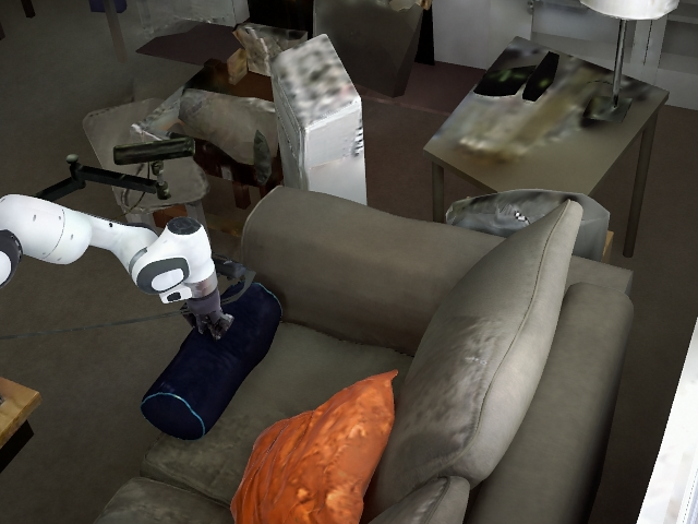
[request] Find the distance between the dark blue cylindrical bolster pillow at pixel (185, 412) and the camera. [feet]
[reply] 6.5
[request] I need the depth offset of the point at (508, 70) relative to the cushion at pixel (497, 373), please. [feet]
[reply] 4.2
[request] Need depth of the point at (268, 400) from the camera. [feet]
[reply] 7.0
